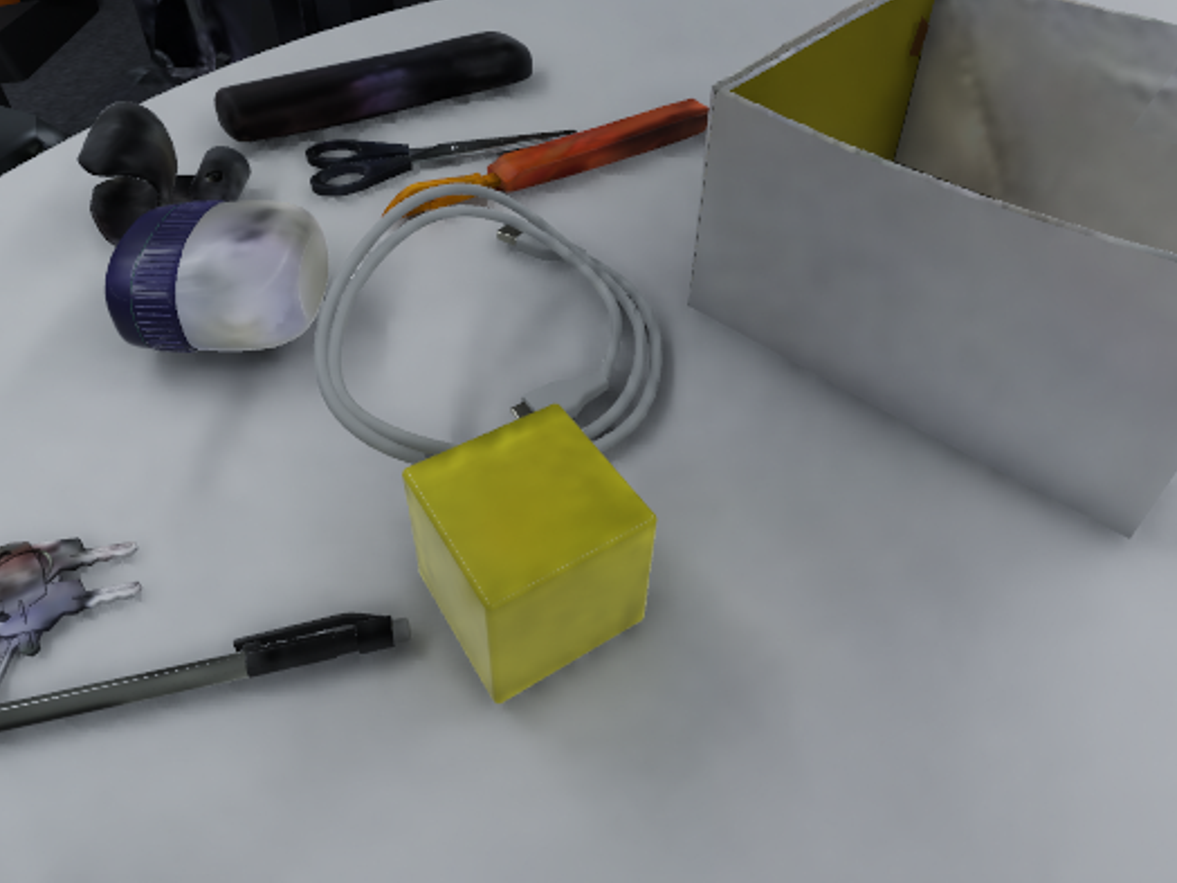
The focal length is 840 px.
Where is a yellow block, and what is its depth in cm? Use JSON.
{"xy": [546, 592], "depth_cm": 20.4}
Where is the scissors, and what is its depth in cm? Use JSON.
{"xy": [391, 158], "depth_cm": 43.9}
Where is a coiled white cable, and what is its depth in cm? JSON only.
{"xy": [340, 403], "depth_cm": 25.0}
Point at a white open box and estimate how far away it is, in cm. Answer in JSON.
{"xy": [1056, 214], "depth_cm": 40.8}
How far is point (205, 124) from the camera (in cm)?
47.8
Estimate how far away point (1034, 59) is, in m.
0.383
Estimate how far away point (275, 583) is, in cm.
25.4
